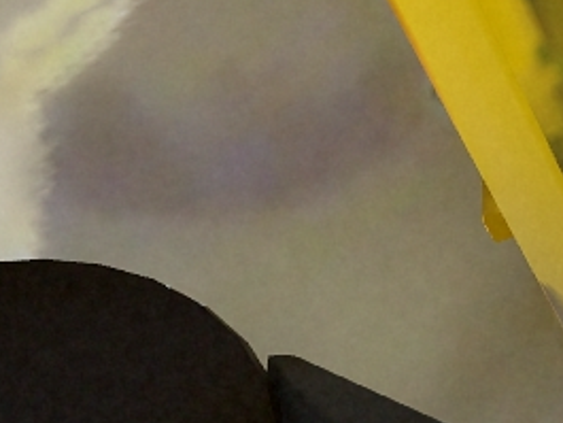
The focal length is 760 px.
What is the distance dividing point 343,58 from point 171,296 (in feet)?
0.133

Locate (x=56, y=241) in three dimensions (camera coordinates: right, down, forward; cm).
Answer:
(-2.8, 0.4, 9.1)

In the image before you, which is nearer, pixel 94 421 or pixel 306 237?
pixel 94 421

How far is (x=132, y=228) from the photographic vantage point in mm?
93

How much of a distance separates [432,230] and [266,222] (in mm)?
23

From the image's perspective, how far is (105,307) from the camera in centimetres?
6.4

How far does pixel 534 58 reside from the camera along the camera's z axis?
1.56 inches

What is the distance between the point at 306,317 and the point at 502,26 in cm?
6.9

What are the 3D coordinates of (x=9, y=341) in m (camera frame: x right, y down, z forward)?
(-0.022, 0.011, 0.060)

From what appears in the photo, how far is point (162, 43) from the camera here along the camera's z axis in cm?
8.6

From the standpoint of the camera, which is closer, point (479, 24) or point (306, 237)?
point (479, 24)

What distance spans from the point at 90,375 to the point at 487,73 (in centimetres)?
3.6

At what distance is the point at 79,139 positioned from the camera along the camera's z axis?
88mm

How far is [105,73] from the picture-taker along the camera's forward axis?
86 mm

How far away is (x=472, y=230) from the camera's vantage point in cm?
10.5

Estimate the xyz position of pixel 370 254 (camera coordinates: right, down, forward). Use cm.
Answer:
(1.2, 0.6, 10.3)

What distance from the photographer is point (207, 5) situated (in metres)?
0.086

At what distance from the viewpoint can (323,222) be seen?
9.9 centimetres
